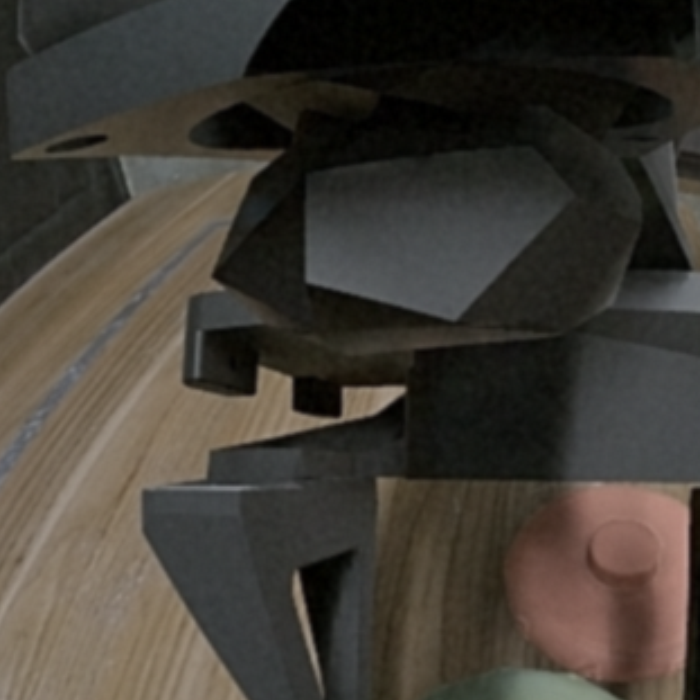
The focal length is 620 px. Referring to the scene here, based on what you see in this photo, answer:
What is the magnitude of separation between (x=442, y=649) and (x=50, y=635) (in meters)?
0.18

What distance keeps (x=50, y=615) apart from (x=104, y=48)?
0.986 feet

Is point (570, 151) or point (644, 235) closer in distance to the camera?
point (570, 151)

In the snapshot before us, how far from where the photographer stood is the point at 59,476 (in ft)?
1.13

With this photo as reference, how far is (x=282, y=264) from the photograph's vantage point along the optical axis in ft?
0.08

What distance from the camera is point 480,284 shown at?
0.063ft

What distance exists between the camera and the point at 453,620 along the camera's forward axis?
20.7cm

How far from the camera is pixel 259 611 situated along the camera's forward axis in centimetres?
8.4

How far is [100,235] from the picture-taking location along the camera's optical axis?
0.78 m

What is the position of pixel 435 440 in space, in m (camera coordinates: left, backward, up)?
(-0.011, -0.075, -0.011)

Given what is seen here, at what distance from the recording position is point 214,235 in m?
0.64

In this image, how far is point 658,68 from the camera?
0.050ft

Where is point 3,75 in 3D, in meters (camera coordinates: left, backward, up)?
(0.431, -0.640, 0.352)

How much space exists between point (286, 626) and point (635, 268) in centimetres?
7.3

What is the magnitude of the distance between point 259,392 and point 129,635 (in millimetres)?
164

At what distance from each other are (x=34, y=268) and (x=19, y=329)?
195 millimetres

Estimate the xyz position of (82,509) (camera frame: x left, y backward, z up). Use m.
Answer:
(0.150, -0.312, -0.078)

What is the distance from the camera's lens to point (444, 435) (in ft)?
0.24

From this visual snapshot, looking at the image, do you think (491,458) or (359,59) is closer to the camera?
(359,59)

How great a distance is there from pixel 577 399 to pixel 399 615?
0.556ft
